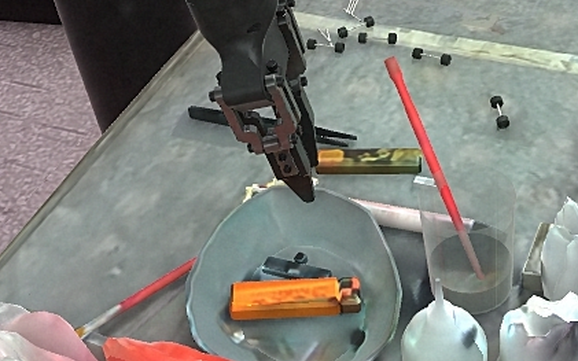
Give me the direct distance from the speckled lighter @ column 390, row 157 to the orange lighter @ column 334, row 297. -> 13 centimeters
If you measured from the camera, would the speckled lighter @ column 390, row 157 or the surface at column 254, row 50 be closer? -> The surface at column 254, row 50
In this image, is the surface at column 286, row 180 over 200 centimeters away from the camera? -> No
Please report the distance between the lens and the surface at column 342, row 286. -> 70 centimeters
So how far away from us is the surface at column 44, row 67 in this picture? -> 229 centimeters
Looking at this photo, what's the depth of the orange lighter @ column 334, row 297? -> 69 centimeters
